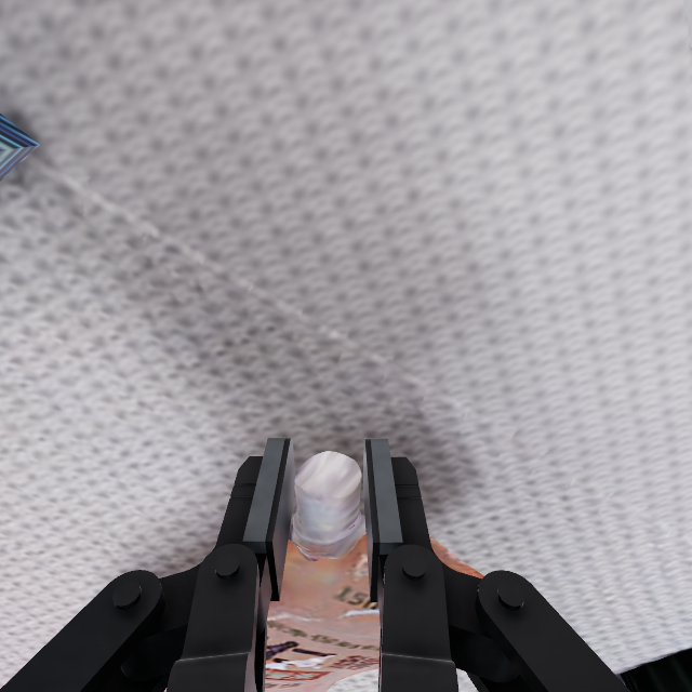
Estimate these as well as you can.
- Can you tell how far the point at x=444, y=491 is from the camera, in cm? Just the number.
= 21.3
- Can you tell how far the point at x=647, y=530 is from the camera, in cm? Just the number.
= 22.7
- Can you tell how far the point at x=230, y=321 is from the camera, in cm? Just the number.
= 17.1
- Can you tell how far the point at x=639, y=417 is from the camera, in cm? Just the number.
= 19.4
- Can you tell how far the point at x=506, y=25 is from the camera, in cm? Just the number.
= 12.8
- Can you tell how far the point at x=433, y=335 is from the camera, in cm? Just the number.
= 17.4
